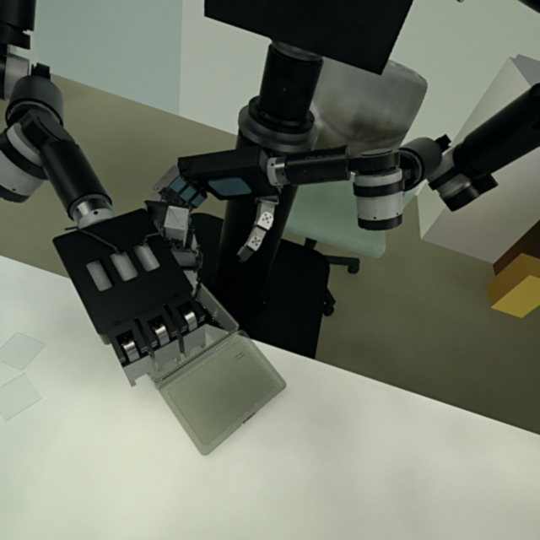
[request] Checking: how far is the clear divider @ x=10, y=353 from my camera right now? I need it in millimetres. Digits only.
[reply] 538
[request] Checking: how far is pixel x=24, y=44 from my camera right now? I need it in millimetres. Digits only.
[reply] 581
[request] Checking: how far is pixel x=198, y=275 from my camera right now? I need it in millimetres. Digits only.
[reply] 1140
[request] Checking: how far is pixel x=156, y=233 from my camera right now? I need it in millimetres. Digits only.
[reply] 393
[request] Checking: how far is pixel x=385, y=161 from my camera right now? I need it in millimetres. Digits only.
[reply] 483
[request] Checking: how far is pixel x=383, y=145 from my camera right now? I need it in millimetres. Digits only.
[reply] 1525
[request] Distance of pixel x=156, y=233 relative to the clear divider @ x=10, y=353? I need it in millimetres. Digits only.
[reply] 345
[request] Find the distance between pixel x=294, y=332 and the camera. I need it in millimetres. Digits only.
[reply] 1081
